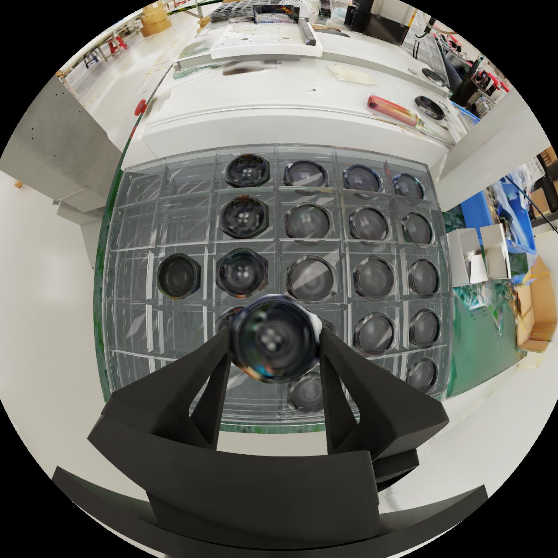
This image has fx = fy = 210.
How far off is the white plate at 287,45 from whoever took this picture? Answer in millimetres. That's 150 millimeters.
does the spot at pixel 234,62 sit further than 80 millimeters away from the lens
Return a boolean. true
Work out how far the small white box at 465,246 is from the camera's viewpoint. Answer in millimetres. Roughly 296 millimeters.
Estimate how far from the lens the round black housing at 239,213 is. Answer in millimetres. Roughly 216 millimeters from the viewpoint.
